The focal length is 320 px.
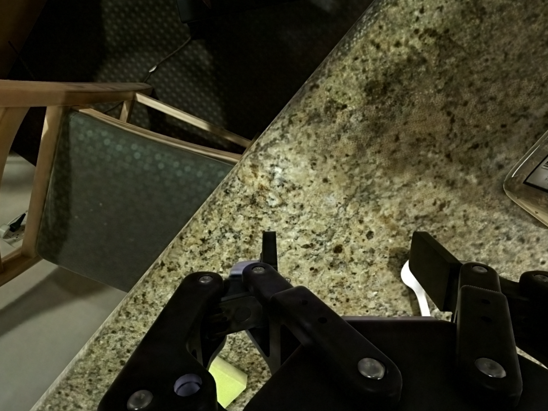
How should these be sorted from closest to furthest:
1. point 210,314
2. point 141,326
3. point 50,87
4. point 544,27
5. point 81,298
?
point 210,314, point 544,27, point 141,326, point 50,87, point 81,298

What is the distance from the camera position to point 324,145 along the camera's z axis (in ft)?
1.153

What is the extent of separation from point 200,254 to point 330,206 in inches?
6.70

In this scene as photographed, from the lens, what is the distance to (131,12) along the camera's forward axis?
1176mm

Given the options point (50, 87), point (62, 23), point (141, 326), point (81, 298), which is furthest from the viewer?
point (62, 23)

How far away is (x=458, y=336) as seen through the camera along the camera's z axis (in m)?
0.080

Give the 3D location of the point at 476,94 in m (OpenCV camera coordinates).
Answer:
(0.208, -0.114, 0.329)

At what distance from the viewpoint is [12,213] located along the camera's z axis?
104.8 centimetres

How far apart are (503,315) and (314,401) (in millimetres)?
56

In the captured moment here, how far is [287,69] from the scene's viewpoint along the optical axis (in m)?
1.221

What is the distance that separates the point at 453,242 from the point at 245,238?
25.0 centimetres

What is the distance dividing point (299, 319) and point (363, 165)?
0.297 m

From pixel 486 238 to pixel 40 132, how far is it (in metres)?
1.576

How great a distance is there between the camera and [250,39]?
46.93 inches

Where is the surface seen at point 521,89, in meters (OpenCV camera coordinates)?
(0.253, -0.119, 0.326)

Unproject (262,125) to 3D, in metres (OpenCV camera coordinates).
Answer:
(-0.045, -0.321, 1.294)

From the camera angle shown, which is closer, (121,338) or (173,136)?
(121,338)

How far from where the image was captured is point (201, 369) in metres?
0.075

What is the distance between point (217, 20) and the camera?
1175 mm

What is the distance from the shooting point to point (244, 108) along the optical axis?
127.5 centimetres

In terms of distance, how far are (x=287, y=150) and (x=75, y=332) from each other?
34.81 inches

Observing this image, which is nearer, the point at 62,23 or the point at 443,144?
the point at 443,144

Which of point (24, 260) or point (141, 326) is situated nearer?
point (141, 326)
